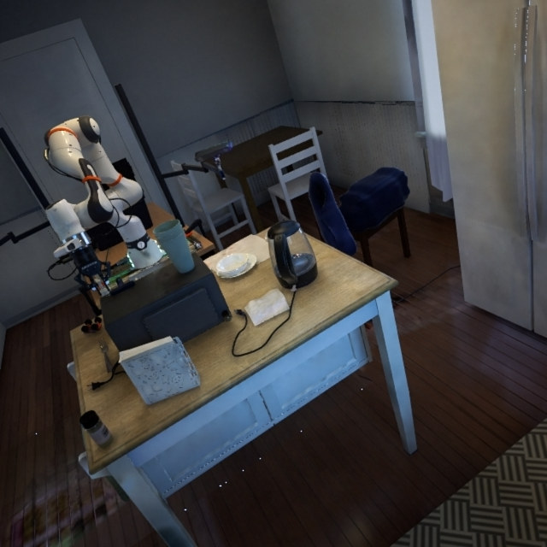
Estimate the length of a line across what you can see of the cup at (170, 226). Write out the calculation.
Actual span ≈ 8.7 cm
Endpoints: (154, 235), (180, 222)
Span in pixels = √((180 − 154)² + (235 − 222)²) = 29 px
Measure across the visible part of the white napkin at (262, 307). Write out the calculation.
Actual span ≈ 13.6 cm
Endpoints: (248, 315), (284, 297)
Span in pixels = √((284 − 248)² + (315 − 297)²) = 40 px
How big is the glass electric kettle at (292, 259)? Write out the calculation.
Actual span ≈ 22.9 cm
Endpoints: (275, 223), (304, 283)
Span in pixels = √((304 − 275)² + (283 − 223)²) = 67 px
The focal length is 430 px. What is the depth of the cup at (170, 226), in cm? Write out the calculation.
Distance from the camera = focal length × actual span ÷ span in pixels = 430 × 8.7 ÷ 29 = 129.0 cm
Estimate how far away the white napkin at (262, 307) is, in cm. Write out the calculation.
Distance from the camera = focal length × actual span ÷ span in pixels = 430 × 13.6 ÷ 40 = 146.2 cm
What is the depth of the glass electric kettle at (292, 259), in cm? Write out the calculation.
Distance from the camera = focal length × actual span ÷ span in pixels = 430 × 22.9 ÷ 67 = 147.0 cm
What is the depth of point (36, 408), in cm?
293.3
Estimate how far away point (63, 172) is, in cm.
159.2
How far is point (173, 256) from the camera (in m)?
1.368
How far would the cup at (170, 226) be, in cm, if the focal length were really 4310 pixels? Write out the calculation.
Distance from the camera = focal length × actual span ÷ span in pixels = 4310 × 8.7 ÷ 29 = 1293.0 cm
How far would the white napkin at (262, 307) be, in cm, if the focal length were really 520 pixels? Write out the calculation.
Distance from the camera = focal length × actual span ÷ span in pixels = 520 × 13.6 ÷ 40 = 176.8 cm
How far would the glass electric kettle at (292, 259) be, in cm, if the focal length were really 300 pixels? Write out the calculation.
Distance from the camera = focal length × actual span ÷ span in pixels = 300 × 22.9 ÷ 67 = 102.5 cm
